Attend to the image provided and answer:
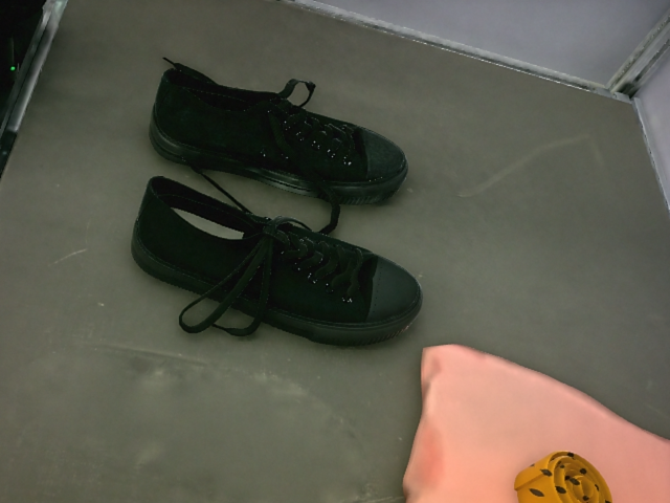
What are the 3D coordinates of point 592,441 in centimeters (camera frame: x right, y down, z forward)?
(22.3, 16.5, 60.9)

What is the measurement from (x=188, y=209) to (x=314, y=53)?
29.7cm

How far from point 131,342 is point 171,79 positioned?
9.03 inches

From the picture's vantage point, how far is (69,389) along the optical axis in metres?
0.508

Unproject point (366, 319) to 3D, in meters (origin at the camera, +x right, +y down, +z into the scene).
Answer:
(0.026, 0.056, 0.580)

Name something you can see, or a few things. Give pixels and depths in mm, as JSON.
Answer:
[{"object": "black shoe", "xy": [198, 133], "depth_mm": 617}, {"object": "lace", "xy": [273, 122], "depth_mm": 634}]

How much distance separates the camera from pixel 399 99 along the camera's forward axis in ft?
2.635

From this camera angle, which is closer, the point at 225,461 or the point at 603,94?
the point at 225,461

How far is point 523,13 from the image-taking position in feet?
3.057

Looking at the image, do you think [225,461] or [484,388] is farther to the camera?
[484,388]

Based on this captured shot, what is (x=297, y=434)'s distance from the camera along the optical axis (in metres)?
0.543

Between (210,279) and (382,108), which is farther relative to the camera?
(382,108)

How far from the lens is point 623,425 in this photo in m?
0.631

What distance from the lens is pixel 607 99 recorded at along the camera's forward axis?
93.8 centimetres

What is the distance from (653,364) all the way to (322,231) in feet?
1.174

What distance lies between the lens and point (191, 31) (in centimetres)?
75.6

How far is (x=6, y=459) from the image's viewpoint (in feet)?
1.540

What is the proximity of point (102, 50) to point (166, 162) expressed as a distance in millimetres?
150
